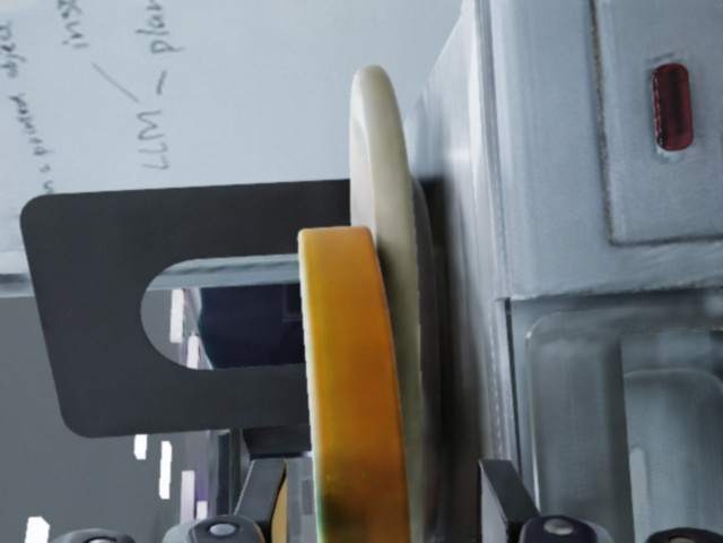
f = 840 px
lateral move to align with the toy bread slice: Left: 0.006 m
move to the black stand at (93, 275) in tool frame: Left: 0.117 m, up: 0.030 m, forward: 0.174 m
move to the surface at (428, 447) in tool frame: Right: 0.017 m, down: 0.015 m, forward: 0.083 m
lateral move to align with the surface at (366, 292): Left: 0.003 m
